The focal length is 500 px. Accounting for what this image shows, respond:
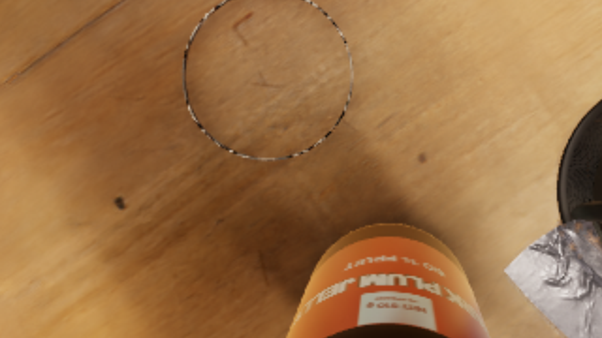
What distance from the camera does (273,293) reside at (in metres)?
0.251

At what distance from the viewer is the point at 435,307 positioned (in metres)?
0.144

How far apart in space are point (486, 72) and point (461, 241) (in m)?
0.080

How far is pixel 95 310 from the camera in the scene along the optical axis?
26.8cm

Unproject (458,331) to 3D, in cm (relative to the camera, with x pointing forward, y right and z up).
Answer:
(13.6, 4.3, -4.4)

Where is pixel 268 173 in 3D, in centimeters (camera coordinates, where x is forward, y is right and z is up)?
(24.3, -1.4, -0.1)

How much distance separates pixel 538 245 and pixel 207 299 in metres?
0.158

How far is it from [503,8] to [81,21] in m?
0.196

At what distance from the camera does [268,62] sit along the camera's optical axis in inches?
9.28

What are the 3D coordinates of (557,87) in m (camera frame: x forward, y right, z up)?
(0.213, 0.118, 0.037)

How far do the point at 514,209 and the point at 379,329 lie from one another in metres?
0.125

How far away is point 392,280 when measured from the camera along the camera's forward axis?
6.20 inches

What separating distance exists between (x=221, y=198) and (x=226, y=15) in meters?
0.085

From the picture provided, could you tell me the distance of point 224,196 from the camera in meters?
0.249

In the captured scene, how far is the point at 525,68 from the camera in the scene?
214 mm

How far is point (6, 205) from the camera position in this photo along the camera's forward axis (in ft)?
0.880

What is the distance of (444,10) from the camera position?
0.712ft
